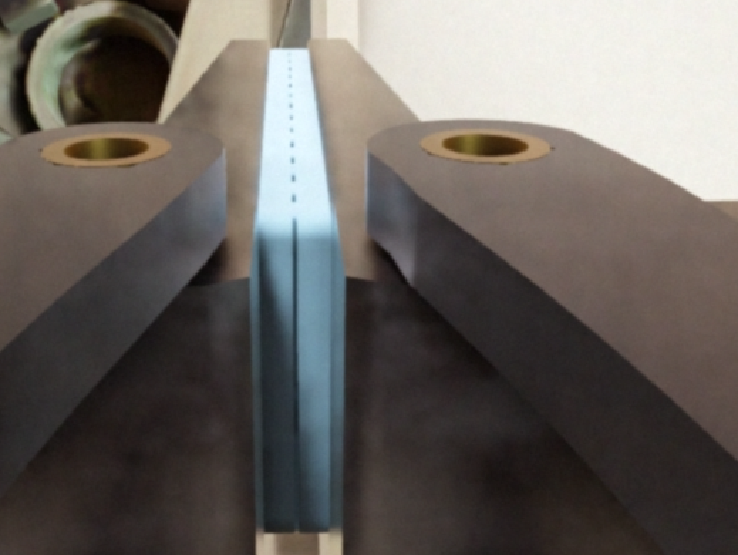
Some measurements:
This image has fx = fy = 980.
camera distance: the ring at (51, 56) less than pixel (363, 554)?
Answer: nope
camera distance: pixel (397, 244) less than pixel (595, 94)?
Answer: yep
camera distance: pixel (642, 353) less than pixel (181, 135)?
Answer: yep
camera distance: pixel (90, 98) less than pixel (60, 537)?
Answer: nope
